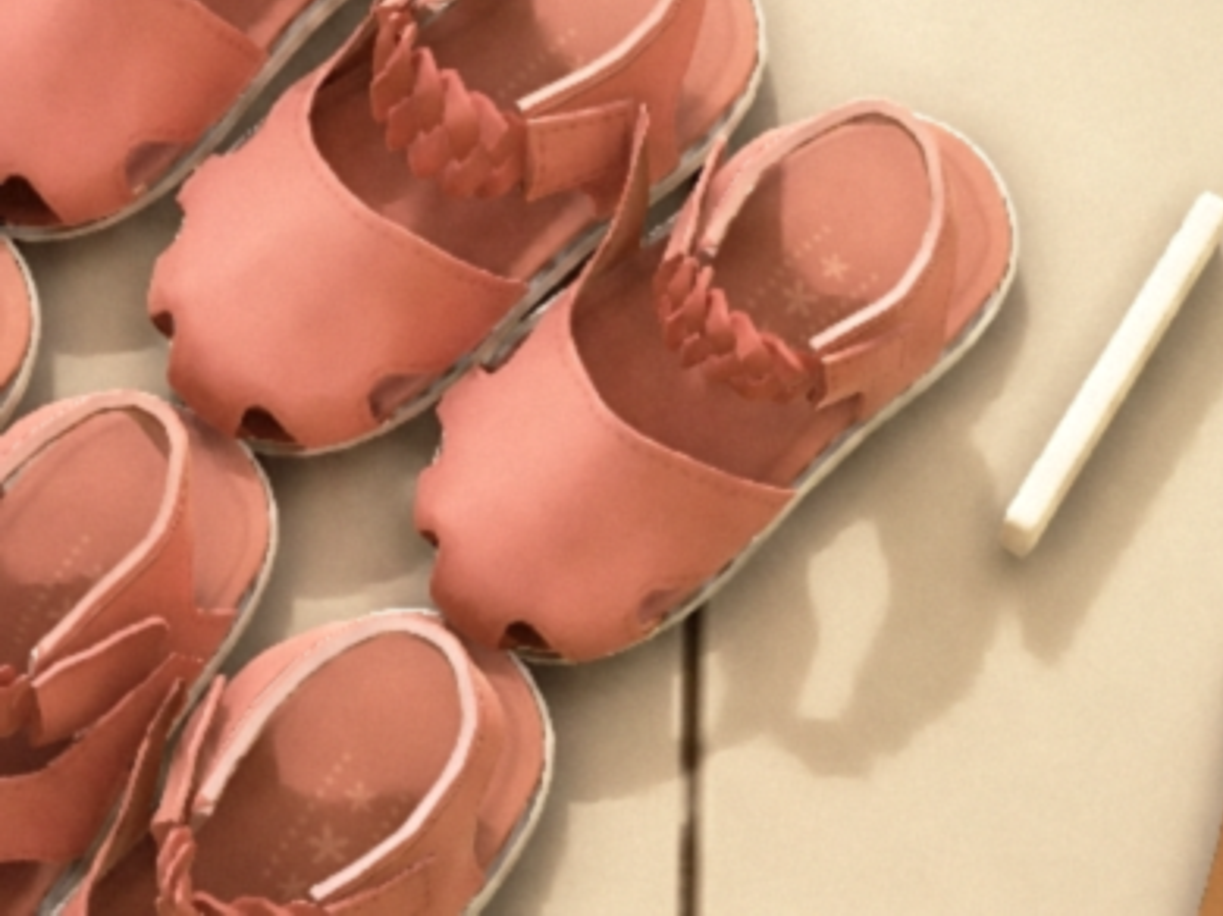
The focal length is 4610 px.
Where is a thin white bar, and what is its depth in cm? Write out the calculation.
Location: (1205, 214)
Opposite edges: (1008, 548), (1221, 197)
Size in pixels = sqrt((1221 - 1008)**2 + (548 - 197)**2) = 411 px
True size ~ 8.5 cm
Depth = focal length * true size / size in pixels = 4610 * 8.5 / 411 = 95.3 cm
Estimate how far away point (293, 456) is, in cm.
95.9
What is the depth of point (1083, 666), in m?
0.95
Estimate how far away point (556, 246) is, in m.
0.96
